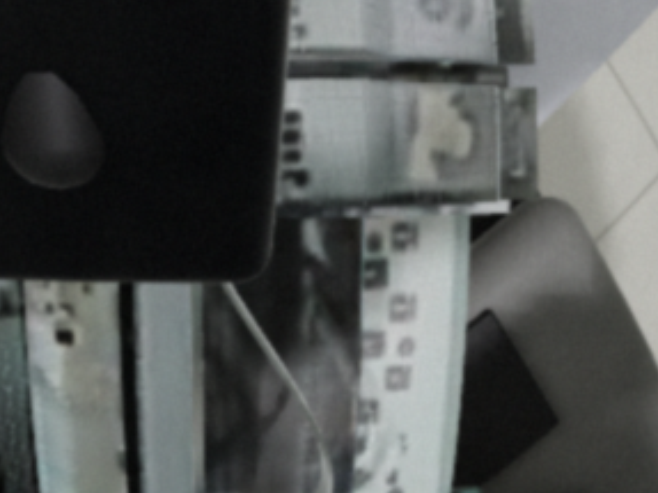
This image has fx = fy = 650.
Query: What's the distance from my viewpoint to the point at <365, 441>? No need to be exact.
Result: about 24 cm
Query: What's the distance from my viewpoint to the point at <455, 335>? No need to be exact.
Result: about 24 cm
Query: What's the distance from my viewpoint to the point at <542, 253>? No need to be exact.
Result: about 59 cm
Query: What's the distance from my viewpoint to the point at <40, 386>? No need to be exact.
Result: about 21 cm
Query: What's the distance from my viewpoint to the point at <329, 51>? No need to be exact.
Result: about 16 cm
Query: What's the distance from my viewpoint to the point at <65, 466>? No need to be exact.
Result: about 21 cm
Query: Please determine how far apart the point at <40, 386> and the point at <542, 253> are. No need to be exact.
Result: about 49 cm
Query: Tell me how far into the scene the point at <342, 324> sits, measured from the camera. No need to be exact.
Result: about 23 cm
